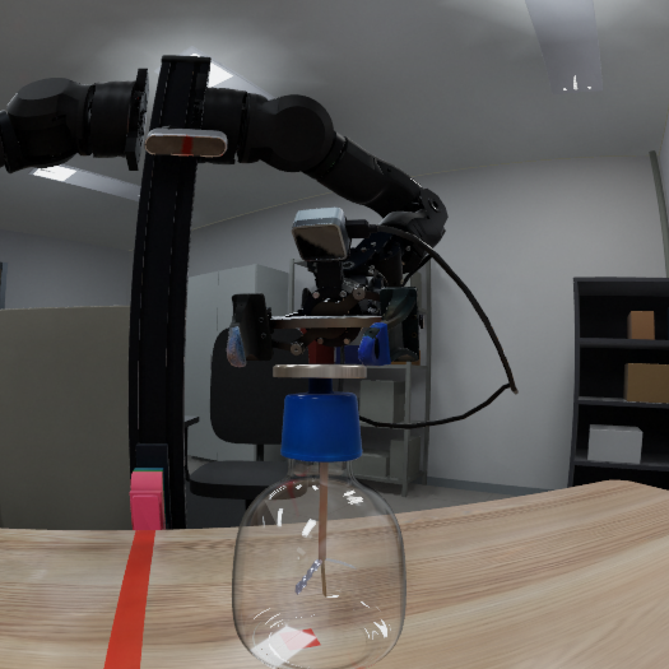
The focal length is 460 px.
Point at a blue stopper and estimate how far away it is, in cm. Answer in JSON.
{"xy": [320, 409], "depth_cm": 21.4}
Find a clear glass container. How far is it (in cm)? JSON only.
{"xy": [310, 552], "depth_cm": 19.2}
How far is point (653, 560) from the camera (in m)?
0.306
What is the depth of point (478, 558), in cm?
35.4
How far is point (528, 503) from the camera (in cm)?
50.3
